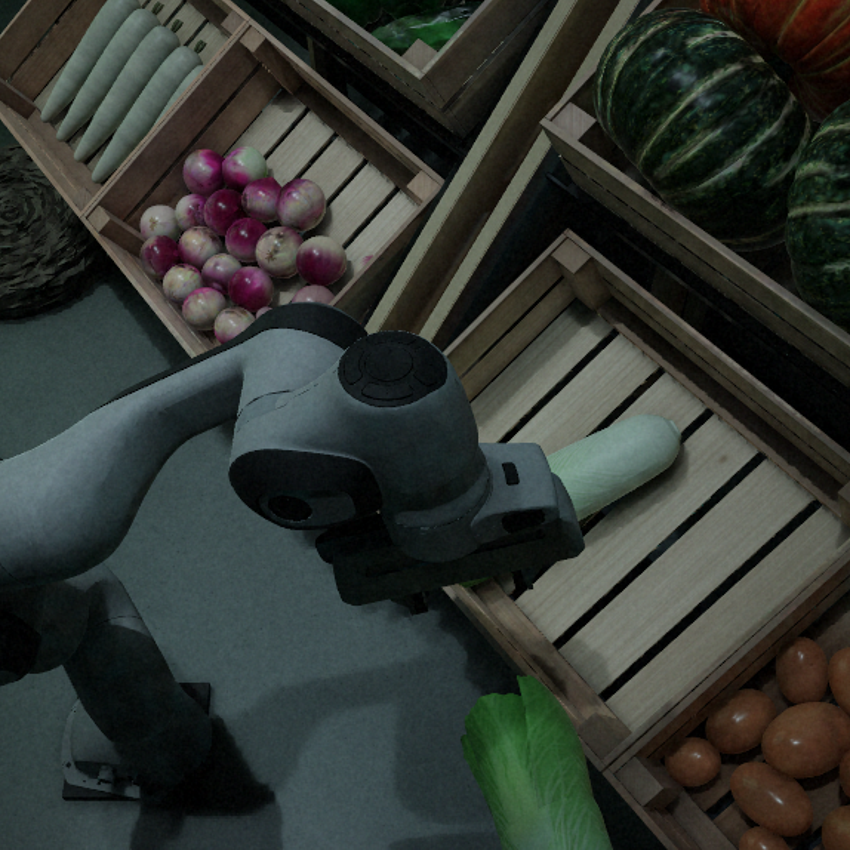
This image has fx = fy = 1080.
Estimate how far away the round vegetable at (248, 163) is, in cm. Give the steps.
True span ≈ 6.2 cm
Edges: (225, 180), (261, 155)
Span in the image = √((261 - 225)² + (180 - 155)²) = 44 px
Depth = focal length · true span / span in the image = 1080 · 6.2 / 44 = 152.2 cm
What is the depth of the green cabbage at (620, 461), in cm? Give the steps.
True span ≈ 7.2 cm
Edges: (604, 428), (634, 488)
Span in the image = √((634 - 604)² + (488 - 428)²) = 67 px
Depth = focal length · true span / span in the image = 1080 · 7.2 / 67 = 116.1 cm
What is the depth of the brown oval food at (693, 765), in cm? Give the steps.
True span ≈ 4.6 cm
Edges: (693, 737), (693, 786)
Span in the image = 786 - 737 = 49 px
Depth = focal length · true span / span in the image = 1080 · 4.6 / 49 = 101.4 cm
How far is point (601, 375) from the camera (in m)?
1.25
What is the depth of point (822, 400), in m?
1.66
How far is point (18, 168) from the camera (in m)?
2.28
